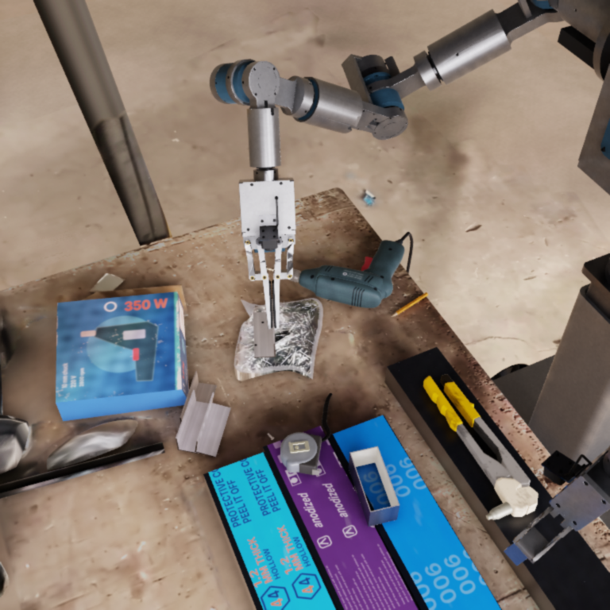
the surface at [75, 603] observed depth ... 1.07 m.
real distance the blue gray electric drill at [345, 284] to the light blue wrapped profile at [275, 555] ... 0.51 m.
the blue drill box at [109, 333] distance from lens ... 1.31 m.
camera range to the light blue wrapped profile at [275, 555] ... 1.07 m.
